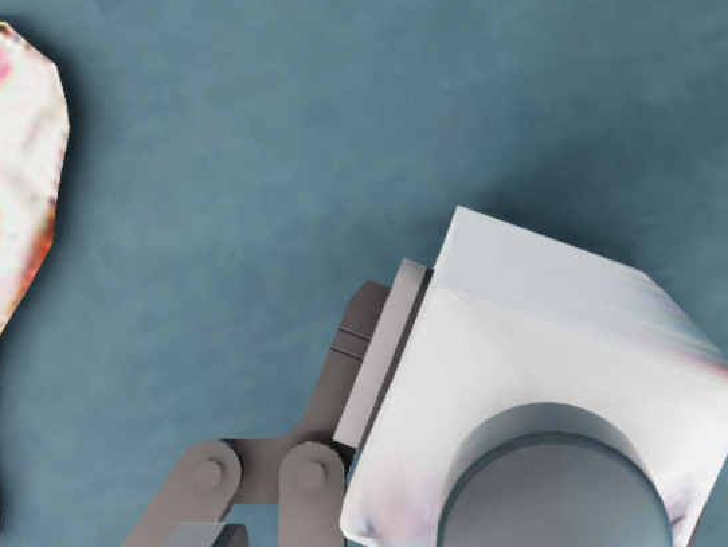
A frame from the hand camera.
Measured from the camera, point (347, 356) is 0.230 metres away.
Taking point (456, 371) as the reference, point (588, 313) is farther away by 0.030 metres.
The distance from the camera to point (366, 362) is 0.226 metres.
Going straight from point (669, 546) to point (220, 538) covers 0.064 metres.
As far as I can tell, point (220, 538) is 0.123 metres from the camera.
The estimated depth of point (669, 546) from the camera is 0.154 metres.
From the lens, point (486, 543) is about 0.156 metres away.
